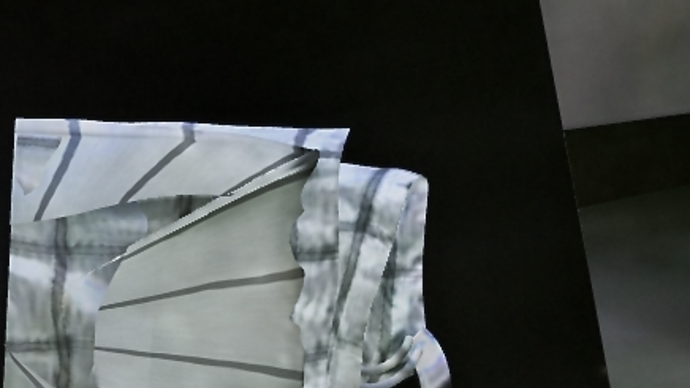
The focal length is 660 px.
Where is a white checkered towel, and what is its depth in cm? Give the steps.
Pixel: (271, 298)
Edges: (6, 340), (444, 357)
Apparent size = √((444 − 6)² + (357 − 340)²) = 438 px
Physical size ≈ 14.8 cm
Distance from the camera = focal length × physical size / apparent size = 660 × 14.8 / 438 = 22.3 cm
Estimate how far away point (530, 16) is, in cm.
22.5
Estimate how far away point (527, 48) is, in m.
0.226
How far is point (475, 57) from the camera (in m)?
0.226
